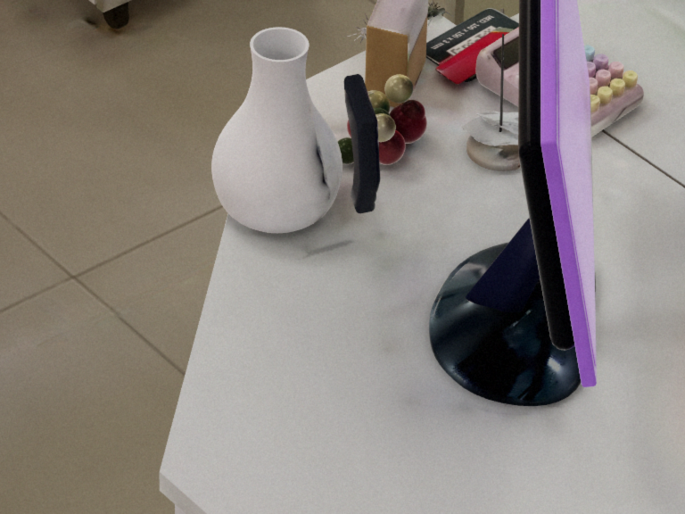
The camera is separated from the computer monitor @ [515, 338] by 3.20 m.
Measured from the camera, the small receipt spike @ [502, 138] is 3.43 m away.
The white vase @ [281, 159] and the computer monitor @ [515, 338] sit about 0.30 m from each other.
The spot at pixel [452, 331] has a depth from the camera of 3.21 m.
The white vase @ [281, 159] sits 3.27 m from the camera.
